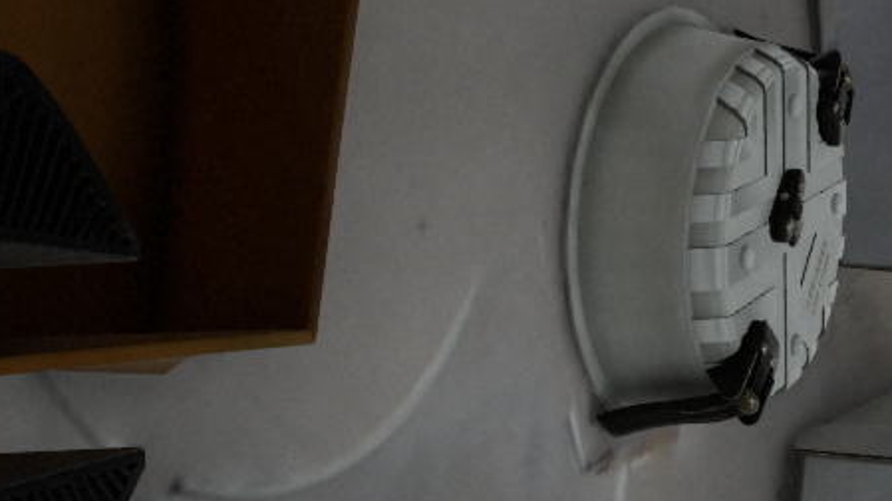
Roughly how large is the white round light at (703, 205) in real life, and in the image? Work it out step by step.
True size ≈ 14.2 cm
Edges: (689, 423), (716, 28)
Apparent size = √((716 - 689)² + (423 - 28)²) = 396 px
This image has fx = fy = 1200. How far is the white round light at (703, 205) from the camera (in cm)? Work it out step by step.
Distance = focal length · true size / apparent size = 1200 · 14.2 / 396 = 43.0 cm
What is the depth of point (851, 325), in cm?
67.4
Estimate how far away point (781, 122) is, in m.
0.43
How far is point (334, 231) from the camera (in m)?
0.31
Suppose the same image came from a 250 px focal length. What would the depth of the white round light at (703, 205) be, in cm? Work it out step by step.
Distance = focal length · true size / apparent size = 250 · 14.2 / 396 = 9.0 cm
